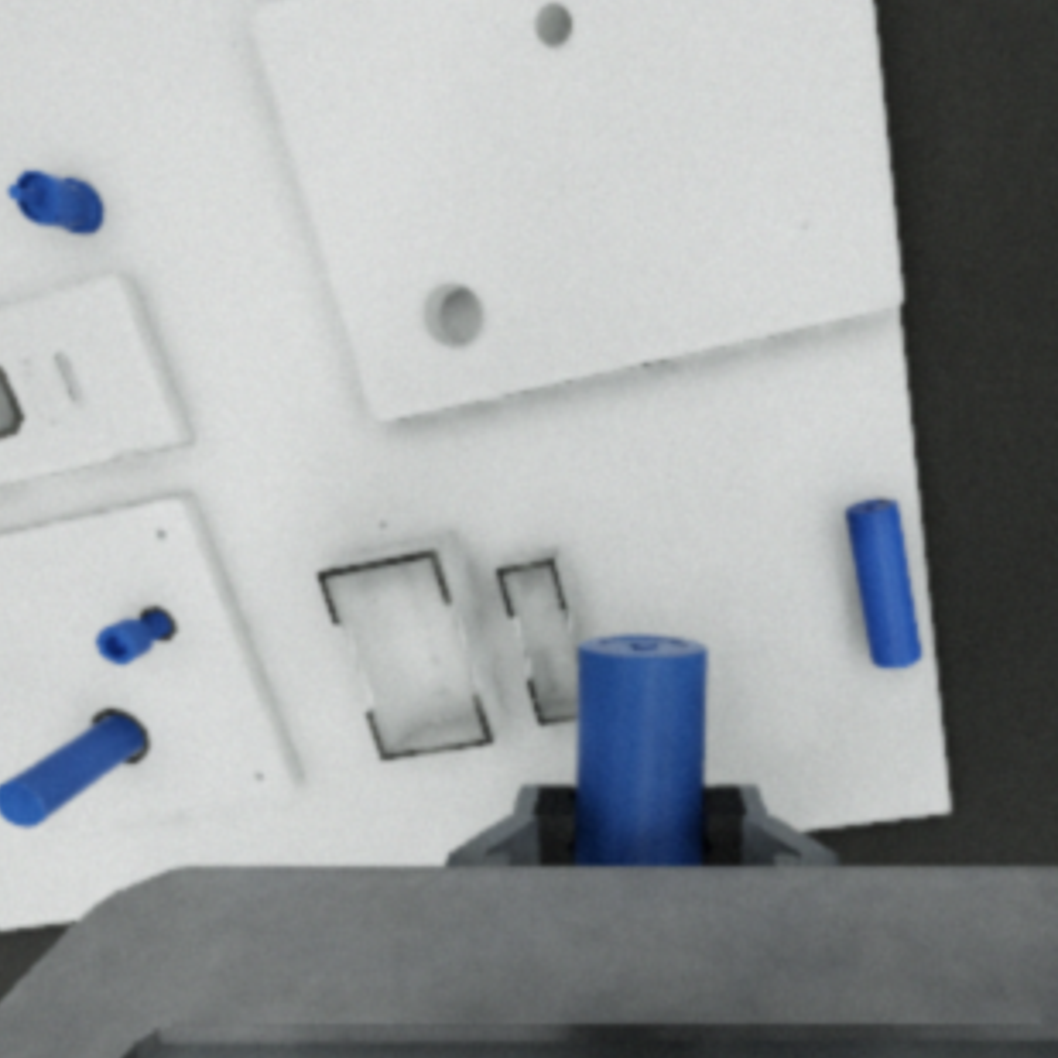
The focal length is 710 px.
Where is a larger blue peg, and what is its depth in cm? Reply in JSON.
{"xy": [77, 761], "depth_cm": 22.8}
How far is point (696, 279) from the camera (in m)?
0.188
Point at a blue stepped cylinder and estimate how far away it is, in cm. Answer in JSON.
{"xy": [87, 217], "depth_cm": 20.6}
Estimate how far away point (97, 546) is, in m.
0.232
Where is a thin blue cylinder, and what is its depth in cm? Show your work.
Location: (888, 607)
Opposite edges: (870, 500), (896, 667)
Size in the image = sqrt((896 - 870)**2 + (667 - 500)**2) = 169 px
Real size ~ 5.1 cm
Depth = focal length * real size / size in the image = 710 * 5.1 / 169 = 21.4 cm
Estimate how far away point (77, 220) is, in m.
0.204
